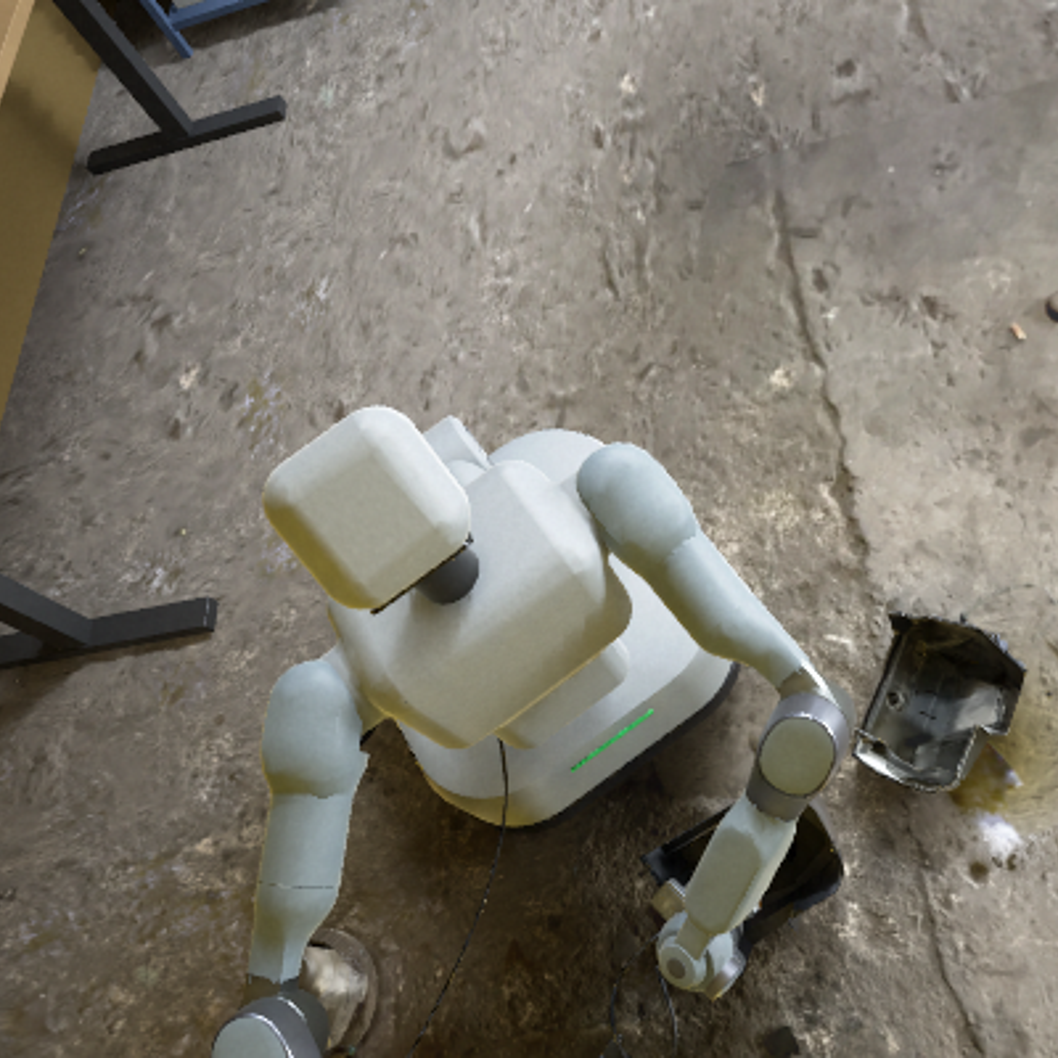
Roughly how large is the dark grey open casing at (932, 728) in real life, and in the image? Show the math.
Actual size ≈ 27.7 cm
Edges: (915, 788), (963, 624)
Size in the image = √((963 - 915)² + (788 - 624)²) = 171 px
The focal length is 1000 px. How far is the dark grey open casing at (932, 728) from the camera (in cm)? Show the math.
Distance from the camera = focal length · actual size / size in the image = 1000 · 27.7 / 171 = 162.0 cm
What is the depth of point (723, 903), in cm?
118.9
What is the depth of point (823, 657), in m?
1.769
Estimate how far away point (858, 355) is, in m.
2.027
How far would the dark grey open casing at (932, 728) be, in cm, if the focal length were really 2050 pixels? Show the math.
Distance from the camera = focal length · actual size / size in the image = 2050 · 27.7 / 171 = 332.1 cm
